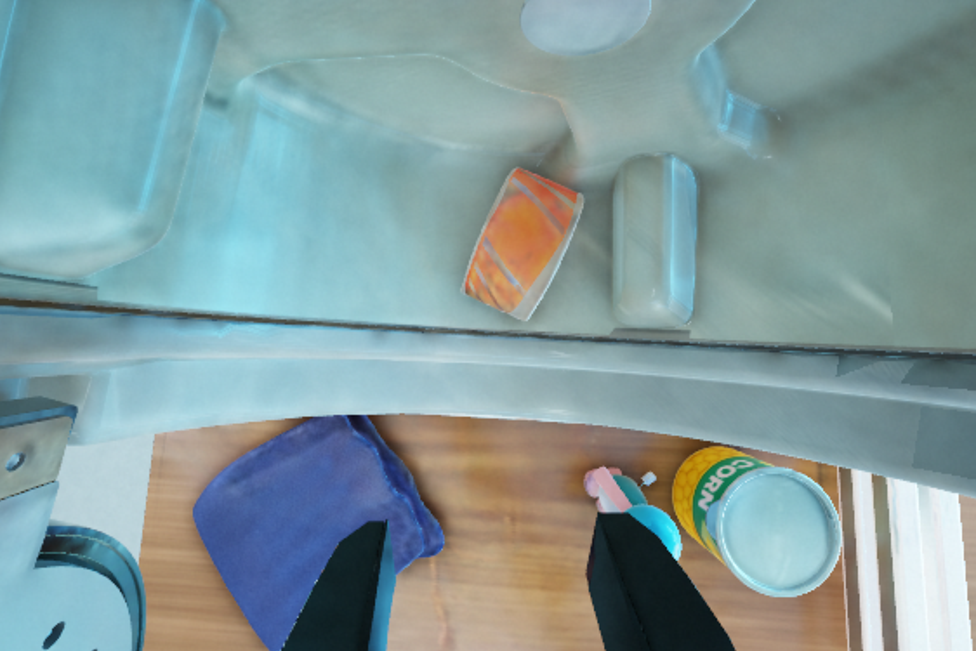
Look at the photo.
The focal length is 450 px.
Looking at this frame, should the TCP go left to align with the corn can at (x=794, y=556)? Return JSON.
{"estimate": false}
Identify whether the spot at (x=80, y=372) is left or right of the gripper in the image. Return JSON.
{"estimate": "left"}
Say how far the tool tip is from the spot at (x=158, y=368). Give it in millimetres. Return JSON.
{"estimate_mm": 118}
my fingertips and the spot at (x=747, y=223), less than 220 millimeters apart? Return JSON.
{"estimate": true}
Along the direction of approach, how far does the corn can at (x=794, y=556) lie ahead of the tips? Give it in millimetres. Return JSON.
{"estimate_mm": 84}
After going 70 millimeters forward, am I still short of the spot at (x=80, y=372)? Return JSON.
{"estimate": false}
